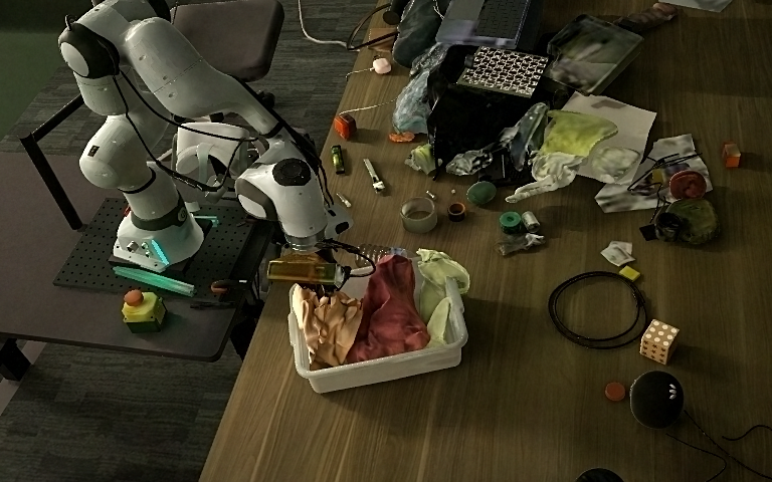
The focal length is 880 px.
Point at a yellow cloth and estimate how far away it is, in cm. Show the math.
Pixel: (570, 132)
Opposite edges: (548, 133), (617, 134)
Size in pixels = sqrt((617 - 548)^2 + (134 - 133)^2) = 69 px
Physical size: about 16.7 cm
Distance from the camera = focal length * physical size / size in pixels = 880 * 16.7 / 69 = 213.0 cm
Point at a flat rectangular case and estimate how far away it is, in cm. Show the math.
Pixel: (612, 47)
Opposite edges: (548, 45), (620, 72)
Size in pixels = sqrt((620 - 548)^2 + (72 - 45)^2) = 77 px
Physical size: about 21.2 cm
Distance from the camera = focal length * physical size / size in pixels = 880 * 21.2 / 77 = 242.3 cm
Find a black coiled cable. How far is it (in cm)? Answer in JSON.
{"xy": [638, 304], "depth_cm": 188.9}
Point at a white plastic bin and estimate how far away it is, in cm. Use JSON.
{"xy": [367, 374], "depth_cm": 181.5}
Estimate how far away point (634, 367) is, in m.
1.80
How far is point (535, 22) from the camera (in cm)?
252.7
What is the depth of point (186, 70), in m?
1.54
